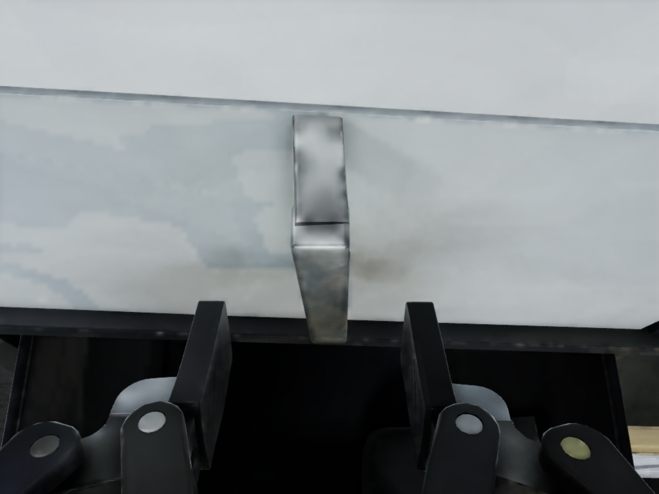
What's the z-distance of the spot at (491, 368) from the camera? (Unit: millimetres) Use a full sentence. The depth of the spot at (491, 368) is 479 millimetres.
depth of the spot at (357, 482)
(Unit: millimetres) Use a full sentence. From the look of it, the spot at (357, 482) is 577 millimetres from the camera.
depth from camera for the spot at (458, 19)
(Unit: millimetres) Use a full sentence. The image puts the spot at (458, 19) at a depth of 102 millimetres.
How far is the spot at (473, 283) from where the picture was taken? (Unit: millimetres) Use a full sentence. The spot at (473, 283) is at a depth of 229 millimetres.
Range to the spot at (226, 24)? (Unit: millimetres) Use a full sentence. The camera sees the spot at (226, 24) at a depth of 104 millimetres.
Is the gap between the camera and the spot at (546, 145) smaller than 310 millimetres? Yep.
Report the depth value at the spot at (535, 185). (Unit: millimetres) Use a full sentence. Seen from the camera, the spot at (535, 185) lies at a depth of 157 millimetres.
